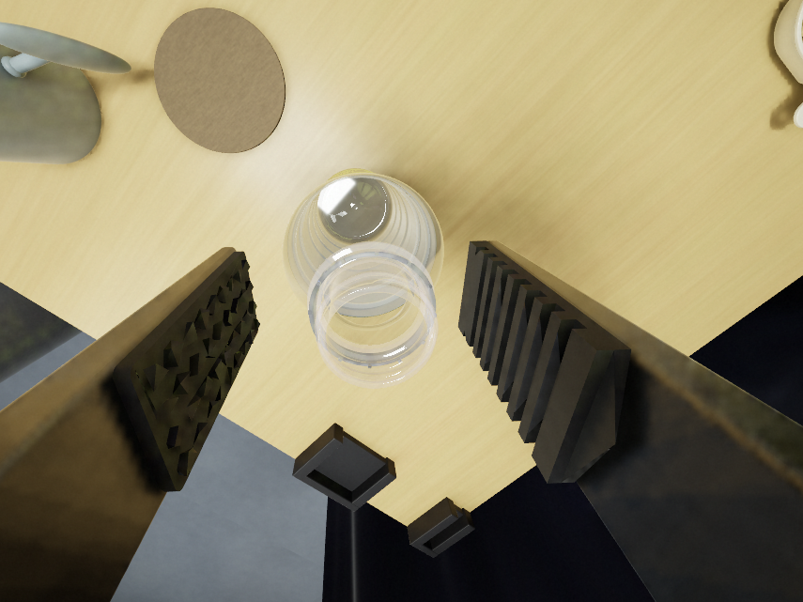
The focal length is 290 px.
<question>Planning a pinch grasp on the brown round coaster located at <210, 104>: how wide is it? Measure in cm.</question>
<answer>My estimate is 10.2 centimeters.</answer>
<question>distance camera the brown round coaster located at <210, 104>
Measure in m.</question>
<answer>Looks like 0.235 meters.</answer>
